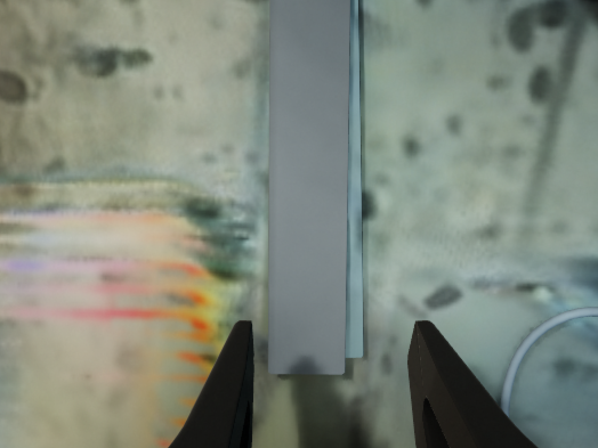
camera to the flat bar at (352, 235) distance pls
around 14.0 centimetres
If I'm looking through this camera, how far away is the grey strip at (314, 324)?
around 14.0 centimetres
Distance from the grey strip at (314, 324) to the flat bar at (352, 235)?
around 2.3 centimetres
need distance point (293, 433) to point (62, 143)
around 9.3 centimetres
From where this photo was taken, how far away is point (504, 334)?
around 14.6 centimetres
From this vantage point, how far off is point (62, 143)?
around 13.9 centimetres
